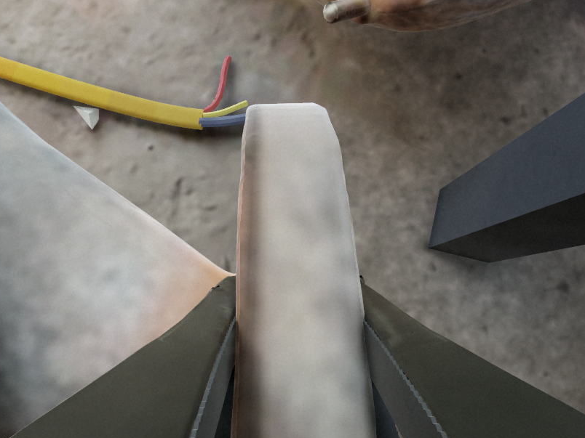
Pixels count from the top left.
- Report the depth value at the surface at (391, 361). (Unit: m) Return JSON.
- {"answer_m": 0.060}
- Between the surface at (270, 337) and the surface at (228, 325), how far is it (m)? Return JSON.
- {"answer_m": 0.006}
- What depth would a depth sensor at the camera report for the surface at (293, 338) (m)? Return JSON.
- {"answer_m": 0.072}
